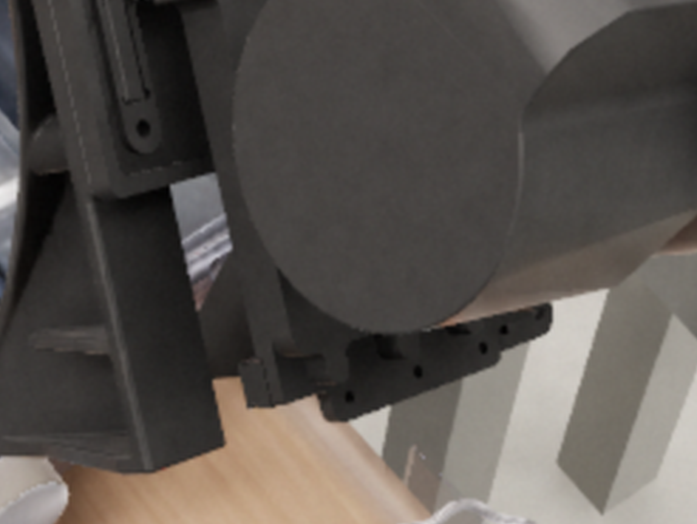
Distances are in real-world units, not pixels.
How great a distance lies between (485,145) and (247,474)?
331 mm

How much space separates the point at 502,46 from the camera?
38.5cm

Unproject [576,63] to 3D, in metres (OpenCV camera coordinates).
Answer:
(0.031, -0.027, 0.382)

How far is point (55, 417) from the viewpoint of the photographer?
552mm

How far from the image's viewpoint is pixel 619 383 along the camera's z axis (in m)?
1.411

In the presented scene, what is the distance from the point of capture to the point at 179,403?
0.514m

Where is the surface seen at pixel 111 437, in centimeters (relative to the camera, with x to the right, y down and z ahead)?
(-4.6, 3.4, 53.7)

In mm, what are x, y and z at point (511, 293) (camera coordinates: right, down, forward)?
(24, 5, 404)

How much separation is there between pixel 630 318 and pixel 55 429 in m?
0.833

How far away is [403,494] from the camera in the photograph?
0.710 metres

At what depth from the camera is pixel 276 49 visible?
41.4 centimetres

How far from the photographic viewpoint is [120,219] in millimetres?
507

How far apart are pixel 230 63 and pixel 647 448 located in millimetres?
999

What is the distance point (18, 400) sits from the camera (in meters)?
0.560

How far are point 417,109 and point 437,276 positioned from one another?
0.024 meters

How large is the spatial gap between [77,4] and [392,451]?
0.835 m

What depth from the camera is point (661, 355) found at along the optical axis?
4.470ft

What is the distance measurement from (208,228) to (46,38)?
19.6cm
